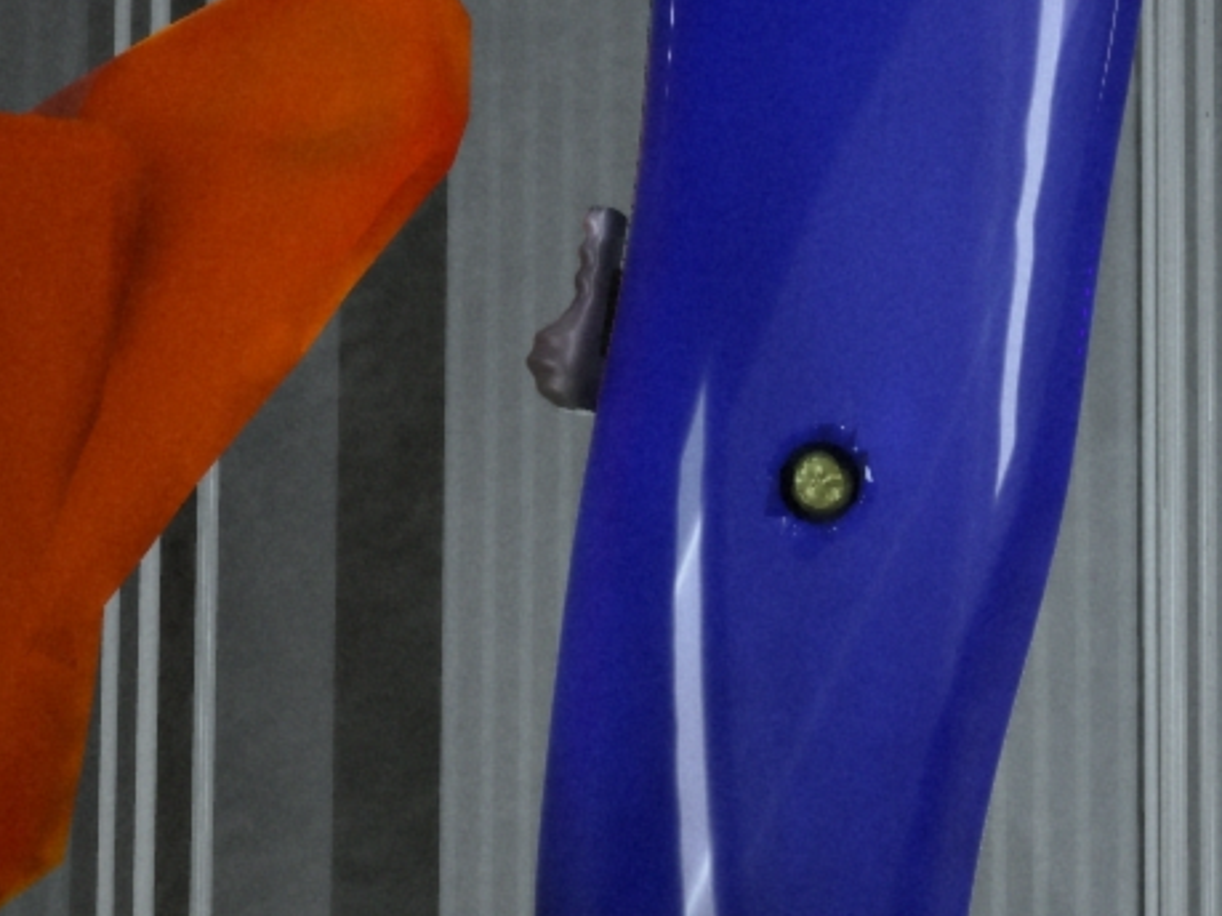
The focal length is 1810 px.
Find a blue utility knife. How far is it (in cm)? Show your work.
Location: (752, 483)
Opposite edges: (567, 579), (1030, 649)
Size in the image = sqrt((1030 - 567)^2 + (649 - 579)^2) = 468 px
Real size: about 3.2 cm
Distance = focal length * real size / size in the image = 1810 * 3.2 / 468 = 12.4 cm
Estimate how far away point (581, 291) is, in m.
0.12
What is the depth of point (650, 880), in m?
0.12
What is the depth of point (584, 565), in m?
0.12
